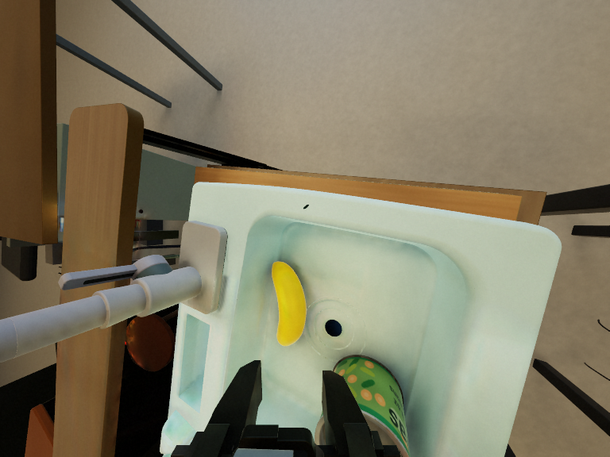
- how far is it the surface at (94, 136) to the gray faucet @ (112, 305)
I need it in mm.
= 235
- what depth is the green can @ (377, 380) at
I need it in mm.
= 152
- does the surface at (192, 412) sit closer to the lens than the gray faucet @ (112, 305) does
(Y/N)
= N
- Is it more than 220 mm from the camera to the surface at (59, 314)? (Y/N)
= N
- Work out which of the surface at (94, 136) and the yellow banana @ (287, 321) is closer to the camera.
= yellow banana @ (287, 321)
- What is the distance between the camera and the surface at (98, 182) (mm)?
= 218
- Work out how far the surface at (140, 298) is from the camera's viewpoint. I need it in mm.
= 125
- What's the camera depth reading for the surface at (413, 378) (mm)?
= 161
